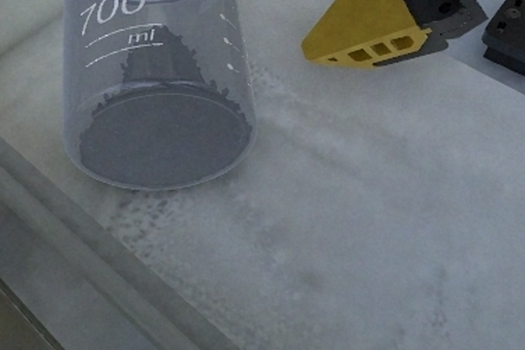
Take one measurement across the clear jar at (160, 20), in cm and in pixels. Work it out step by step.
Real size ≈ 8.2 cm
Endpoints: (62, 24), (240, 18)
Apparent size = √((240 - 62)² + (24 - 18)²) = 178 px
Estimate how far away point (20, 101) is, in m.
0.312
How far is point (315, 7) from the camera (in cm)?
35.1
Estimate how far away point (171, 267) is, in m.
0.254
